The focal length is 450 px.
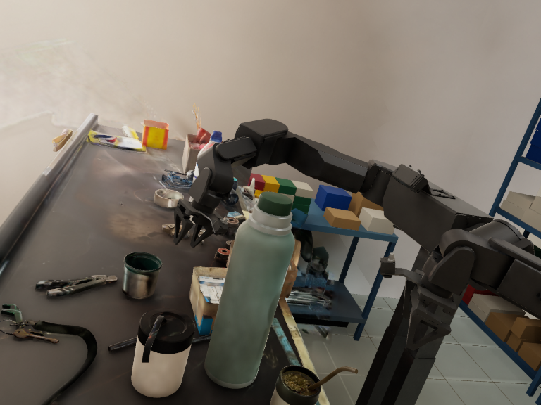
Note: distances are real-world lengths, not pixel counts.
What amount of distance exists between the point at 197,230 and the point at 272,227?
1.599 ft

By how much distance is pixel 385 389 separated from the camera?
137.3 centimetres

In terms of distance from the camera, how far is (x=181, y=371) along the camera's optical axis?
0.684 metres

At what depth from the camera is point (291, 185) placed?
242.8cm

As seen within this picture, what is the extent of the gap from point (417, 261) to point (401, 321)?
18.2 cm

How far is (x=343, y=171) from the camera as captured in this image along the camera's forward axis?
1.241 m

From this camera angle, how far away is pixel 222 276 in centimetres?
95.5

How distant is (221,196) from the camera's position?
1.057m

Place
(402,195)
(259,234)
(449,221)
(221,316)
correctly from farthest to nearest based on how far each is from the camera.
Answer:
1. (402,195)
2. (449,221)
3. (221,316)
4. (259,234)

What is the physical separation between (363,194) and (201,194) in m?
0.503

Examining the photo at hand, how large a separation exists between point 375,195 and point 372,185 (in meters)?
0.031

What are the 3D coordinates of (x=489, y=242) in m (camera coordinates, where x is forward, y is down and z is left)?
(0.736, 0.067, -0.362)

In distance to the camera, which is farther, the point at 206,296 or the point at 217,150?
the point at 217,150

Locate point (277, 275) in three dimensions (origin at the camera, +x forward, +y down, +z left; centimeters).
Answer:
(67.2, 11.0, -1.0)

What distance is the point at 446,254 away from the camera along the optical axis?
73.2cm

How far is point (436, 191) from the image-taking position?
3.654 ft

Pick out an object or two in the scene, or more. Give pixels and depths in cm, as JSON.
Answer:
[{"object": "green bottle", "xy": [228, 348], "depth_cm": 70.8}, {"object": "steel cup", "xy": [139, 283], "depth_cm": 87.7}, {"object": "lidded container", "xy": [169, 373], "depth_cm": 66.4}, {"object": "keychain", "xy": [41, 324], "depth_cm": 75.0}, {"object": "mate cup", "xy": [287, 390], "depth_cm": 65.9}]

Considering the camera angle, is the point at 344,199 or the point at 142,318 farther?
the point at 344,199
